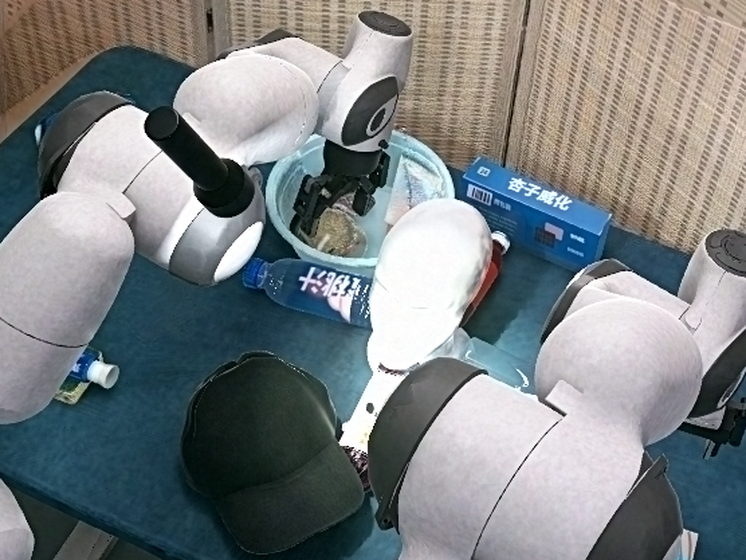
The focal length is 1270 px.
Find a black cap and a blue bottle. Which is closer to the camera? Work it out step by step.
Black cap: pixel (281, 437), depth ≈ 144.4 cm
Blue bottle: pixel (283, 277), depth ≈ 169.0 cm
Comparison: 144.4 < 169.0
Answer: black cap
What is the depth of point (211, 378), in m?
1.490
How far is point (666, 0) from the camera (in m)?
1.803
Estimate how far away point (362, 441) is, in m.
1.524
